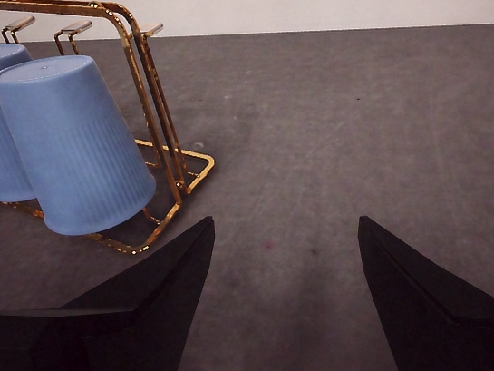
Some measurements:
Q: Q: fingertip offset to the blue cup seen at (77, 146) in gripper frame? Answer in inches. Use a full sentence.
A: The hand-frame displacement from the fingertips to the blue cup seen at (77, 146) is 5.2in to the left, 0.2in up and 3.1in forward.
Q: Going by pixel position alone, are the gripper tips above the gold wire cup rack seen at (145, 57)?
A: No.
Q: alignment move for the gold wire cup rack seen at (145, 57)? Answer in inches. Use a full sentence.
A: For the TCP to aim directly at the gold wire cup rack seen at (145, 57), the required in-plane correction is 3.9in to the left and 2.2in up.
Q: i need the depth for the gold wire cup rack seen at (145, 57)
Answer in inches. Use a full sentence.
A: The gold wire cup rack seen at (145, 57) is at a depth of 8.7in.
